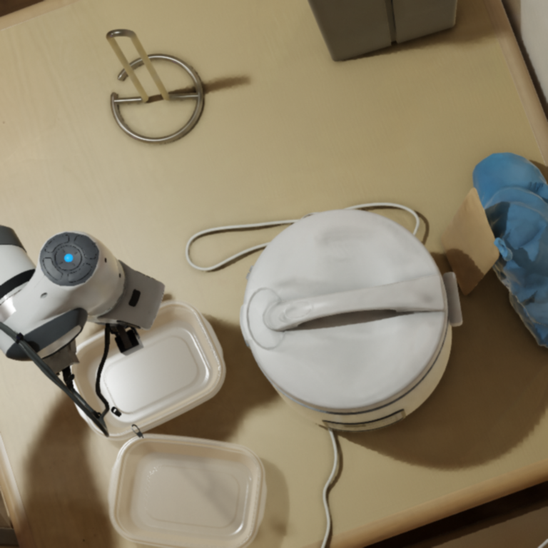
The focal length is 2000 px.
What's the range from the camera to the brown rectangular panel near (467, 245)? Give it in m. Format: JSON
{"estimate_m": 2.68}
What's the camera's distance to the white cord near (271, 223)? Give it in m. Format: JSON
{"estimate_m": 2.82}
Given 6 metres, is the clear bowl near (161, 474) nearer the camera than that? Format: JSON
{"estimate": true}
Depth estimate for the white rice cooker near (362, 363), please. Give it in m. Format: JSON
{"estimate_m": 2.54}
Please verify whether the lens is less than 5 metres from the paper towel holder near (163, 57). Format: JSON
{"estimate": true}
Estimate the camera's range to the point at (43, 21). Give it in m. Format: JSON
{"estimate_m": 2.94}
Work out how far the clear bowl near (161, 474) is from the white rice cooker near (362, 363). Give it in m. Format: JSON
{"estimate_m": 0.38}
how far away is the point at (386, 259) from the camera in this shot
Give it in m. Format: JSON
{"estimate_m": 2.56}
